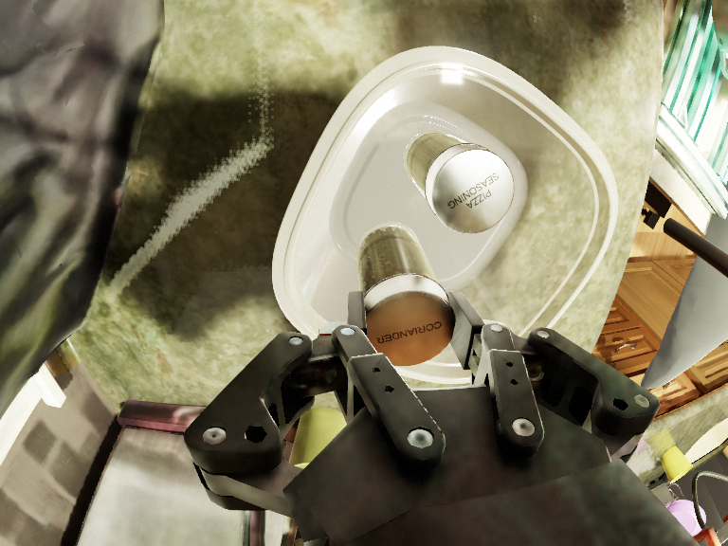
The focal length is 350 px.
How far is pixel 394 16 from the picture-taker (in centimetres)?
18.7

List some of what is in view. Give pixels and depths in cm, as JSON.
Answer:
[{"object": "yellow green cup", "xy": [681, 465], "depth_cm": 55.5}]

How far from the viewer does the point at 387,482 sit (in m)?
0.064

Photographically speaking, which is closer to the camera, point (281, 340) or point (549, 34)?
point (281, 340)

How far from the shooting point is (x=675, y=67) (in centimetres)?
26.7

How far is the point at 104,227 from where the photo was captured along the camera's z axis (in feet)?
0.770

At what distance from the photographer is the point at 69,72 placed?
0.461 ft

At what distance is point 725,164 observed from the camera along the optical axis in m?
0.328

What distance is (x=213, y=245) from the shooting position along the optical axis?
0.854 feet

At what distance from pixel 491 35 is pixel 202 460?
275mm

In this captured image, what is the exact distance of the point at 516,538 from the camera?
3.0 centimetres

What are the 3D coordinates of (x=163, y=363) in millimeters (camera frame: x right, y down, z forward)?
(-213, 96, 320)

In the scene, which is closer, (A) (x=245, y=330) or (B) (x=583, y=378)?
(B) (x=583, y=378)

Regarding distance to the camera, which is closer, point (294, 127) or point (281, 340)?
point (281, 340)

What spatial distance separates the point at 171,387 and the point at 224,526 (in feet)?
0.550

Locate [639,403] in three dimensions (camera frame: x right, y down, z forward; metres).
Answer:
(0.083, 0.039, 0.077)

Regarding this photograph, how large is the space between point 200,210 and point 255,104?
0.091 metres

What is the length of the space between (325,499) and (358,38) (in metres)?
0.240
